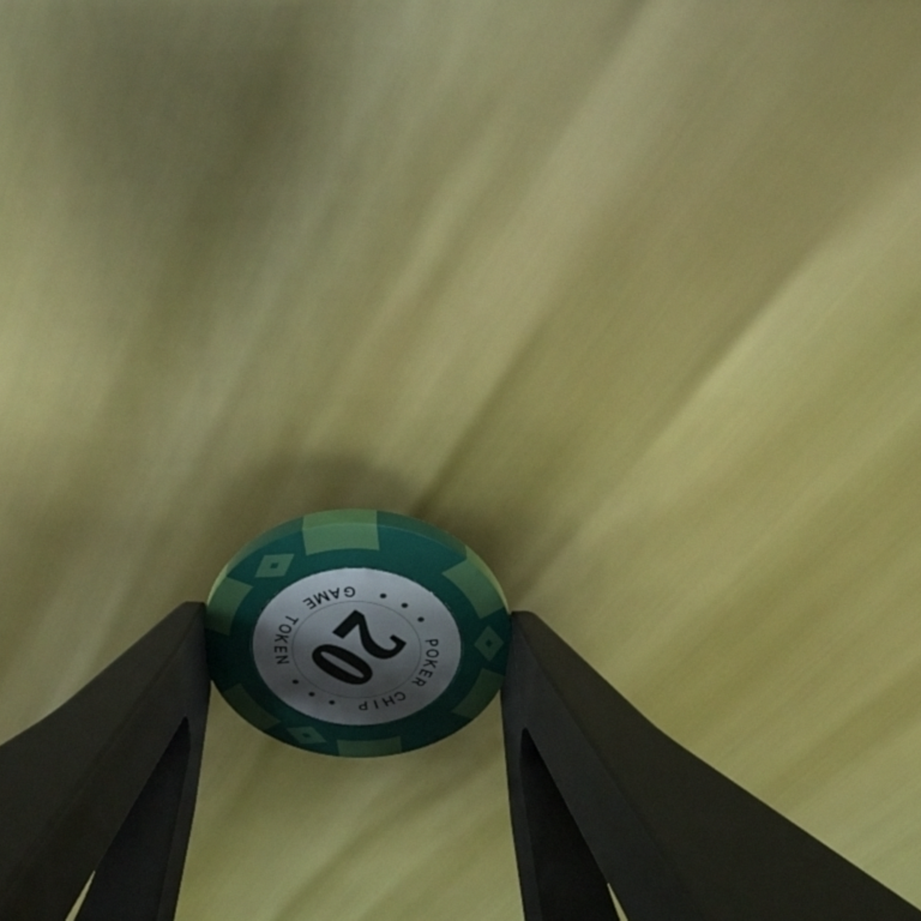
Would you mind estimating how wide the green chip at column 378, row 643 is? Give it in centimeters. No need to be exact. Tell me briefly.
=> Somewhere near 4 centimetres.
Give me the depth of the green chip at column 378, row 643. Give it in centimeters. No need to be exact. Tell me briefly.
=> Around 11 centimetres.
